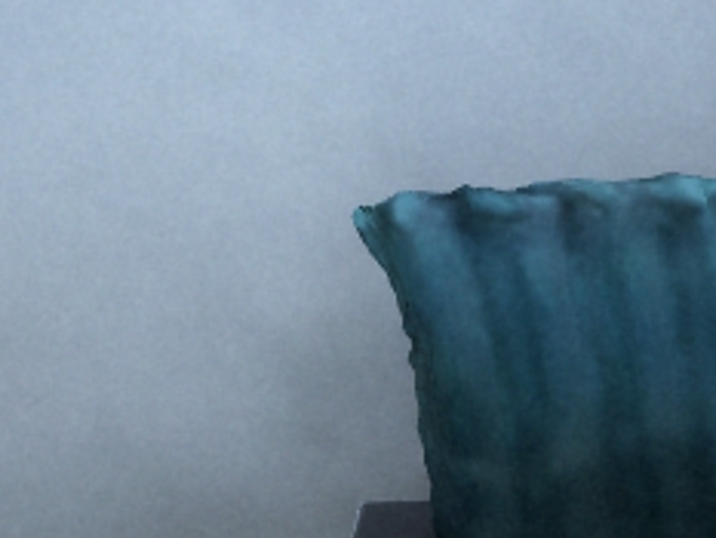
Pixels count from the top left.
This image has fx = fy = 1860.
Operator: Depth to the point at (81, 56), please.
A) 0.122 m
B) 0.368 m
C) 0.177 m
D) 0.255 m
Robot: C
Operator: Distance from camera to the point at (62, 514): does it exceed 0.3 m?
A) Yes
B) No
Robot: B
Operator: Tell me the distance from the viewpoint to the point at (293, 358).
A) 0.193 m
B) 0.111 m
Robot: A
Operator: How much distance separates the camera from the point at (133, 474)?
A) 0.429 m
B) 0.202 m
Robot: B
